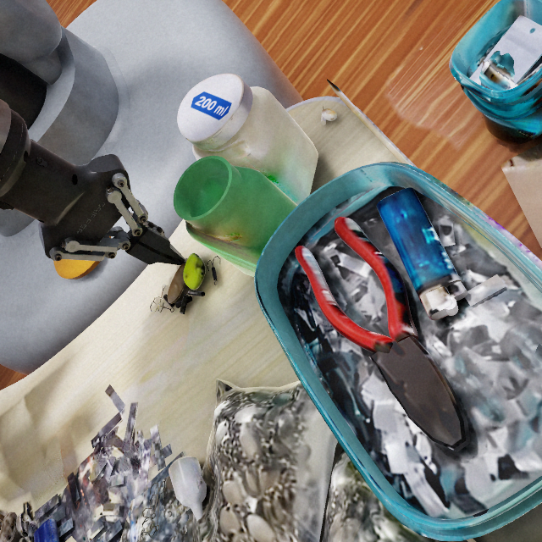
### The blue tub @ (511, 11) and the red-handled pliers @ (451, 431): which one is nearer to the camera? Tell me briefly.
Closer: the red-handled pliers

### Which would the camera see as farther away: the blue lighter @ (433, 284) or the white rectangular packaging @ (523, 52)? Tell me briefly.
the white rectangular packaging

### Work out how far the spot at (204, 495) is from the camera's viewpoint. No need to be exact. Tell me briefly.
Roughly 42 centimeters.

### What's the depth of the spot at (149, 172) in this frame? No need to be exact. Tell me briefly.
Somewhere near 63 centimeters.

### How much more depth does the spot at (347, 87) have than the spot at (514, 353)? No need to be exact. Tell me briefly.
60 centimeters more distance.

### What's the camera-distance offset of the spot at (495, 171) beyond the spot at (437, 455)? No need to be exact. Tell me briefly.
I'd say 40 centimeters.

